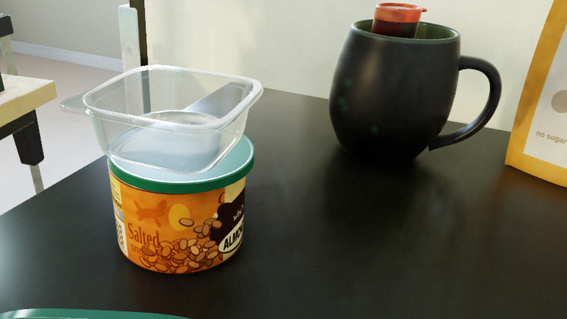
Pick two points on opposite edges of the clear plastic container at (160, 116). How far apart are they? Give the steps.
Actual span ≈ 10.0 cm
Edges: (60, 102), (243, 129)
Span in the image = sqrt((243 - 60)^2 + (129 - 102)^2) = 185 px
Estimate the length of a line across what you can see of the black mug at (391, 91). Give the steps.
Actual span ≈ 13.6 cm
Edges: (330, 89), (500, 96)
Span in the image = sqrt((500 - 330)^2 + (96 - 89)^2) = 170 px
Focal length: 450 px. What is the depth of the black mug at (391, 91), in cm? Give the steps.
Depth = focal length * actual span / span in the image = 450 * 13.6 / 170 = 36.0 cm
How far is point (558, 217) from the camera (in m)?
0.337
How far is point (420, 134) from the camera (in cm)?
37.1
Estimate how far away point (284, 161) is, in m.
0.405
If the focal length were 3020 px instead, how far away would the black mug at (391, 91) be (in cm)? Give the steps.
Depth = focal length * actual span / span in the image = 3020 * 13.6 / 170 = 241.6 cm
